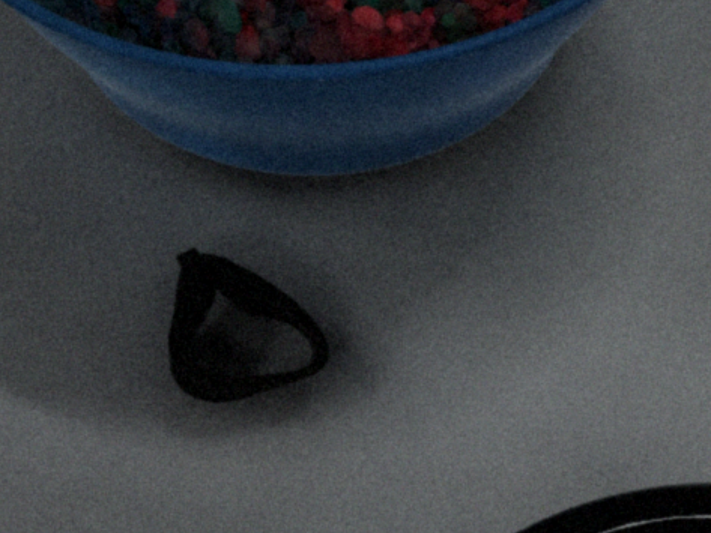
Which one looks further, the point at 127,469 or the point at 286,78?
the point at 127,469

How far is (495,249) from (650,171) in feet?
0.14

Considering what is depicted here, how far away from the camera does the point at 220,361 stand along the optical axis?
0.951 ft

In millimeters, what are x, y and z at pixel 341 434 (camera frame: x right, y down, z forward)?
(-3, 34, 280)

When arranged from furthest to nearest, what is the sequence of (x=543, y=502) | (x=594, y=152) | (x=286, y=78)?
(x=594, y=152) → (x=543, y=502) → (x=286, y=78)

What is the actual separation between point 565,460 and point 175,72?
109mm

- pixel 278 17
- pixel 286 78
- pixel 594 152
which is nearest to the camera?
pixel 286 78

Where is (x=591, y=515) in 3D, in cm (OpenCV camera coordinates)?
(2.9, 3.0, 16.7)

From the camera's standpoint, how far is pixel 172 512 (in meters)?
0.27

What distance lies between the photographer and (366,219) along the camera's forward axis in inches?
12.26

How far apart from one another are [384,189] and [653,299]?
0.216 ft

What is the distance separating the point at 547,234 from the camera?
308mm

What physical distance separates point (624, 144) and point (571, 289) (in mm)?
44

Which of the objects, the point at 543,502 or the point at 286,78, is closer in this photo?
the point at 286,78

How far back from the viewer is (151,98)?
0.914 feet

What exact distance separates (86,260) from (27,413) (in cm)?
4.0

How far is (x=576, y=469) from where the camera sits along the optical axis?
275 mm

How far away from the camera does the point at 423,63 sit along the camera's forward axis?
249 mm

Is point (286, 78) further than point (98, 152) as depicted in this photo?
No

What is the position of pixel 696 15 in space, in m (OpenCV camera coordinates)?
(0.087, -0.064, 0.348)

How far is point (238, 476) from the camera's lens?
0.27 m

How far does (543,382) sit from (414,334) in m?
0.03

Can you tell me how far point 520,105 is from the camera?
331 millimetres
